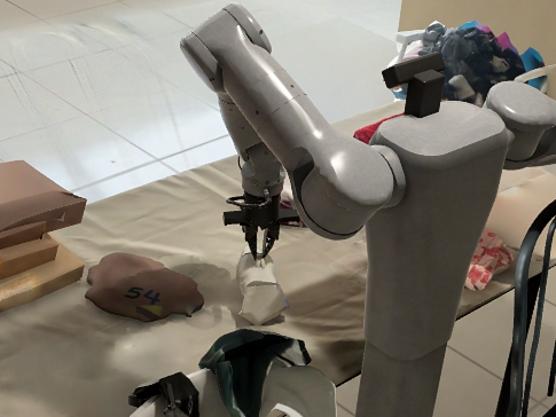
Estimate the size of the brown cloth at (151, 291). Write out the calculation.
Physical size ≈ 24.2 cm
Edge pixels: (88, 275), (203, 304)
Size in pixels = sqrt((203 - 88)^2 + (304 - 275)^2) = 119 px
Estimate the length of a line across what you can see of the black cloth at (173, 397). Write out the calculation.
Physical size ≈ 9.5 cm
Edge pixels: (144, 383), (199, 409)
Size in pixels = sqrt((199 - 144)^2 + (409 - 383)^2) = 61 px
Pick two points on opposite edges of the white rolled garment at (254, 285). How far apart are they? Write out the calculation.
Physical size ≈ 7.8 cm
Edge pixels: (239, 285), (280, 285)
Size in pixels = 280 - 239 = 41 px
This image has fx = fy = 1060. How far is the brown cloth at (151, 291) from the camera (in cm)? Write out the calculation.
Distance from the camera = focal length * physical size / size in pixels = 1060 * 24.2 / 119 = 215.6 cm
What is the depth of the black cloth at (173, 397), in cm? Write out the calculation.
Distance from the camera = focal length * physical size / size in pixels = 1060 * 9.5 / 61 = 165.1 cm
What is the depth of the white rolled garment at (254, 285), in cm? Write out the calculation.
Distance from the camera = focal length * physical size / size in pixels = 1060 * 7.8 / 41 = 201.7 cm
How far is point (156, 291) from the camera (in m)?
2.038
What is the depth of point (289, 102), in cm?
152.8
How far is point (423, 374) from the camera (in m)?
1.871
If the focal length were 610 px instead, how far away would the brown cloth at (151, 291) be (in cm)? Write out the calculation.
Distance from the camera = focal length * physical size / size in pixels = 610 * 24.2 / 119 = 124.1 cm
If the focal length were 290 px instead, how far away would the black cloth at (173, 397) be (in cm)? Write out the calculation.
Distance from the camera = focal length * physical size / size in pixels = 290 * 9.5 / 61 = 45.2 cm
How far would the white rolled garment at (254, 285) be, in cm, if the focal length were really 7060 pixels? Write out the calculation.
Distance from the camera = focal length * physical size / size in pixels = 7060 * 7.8 / 41 = 1343.1 cm
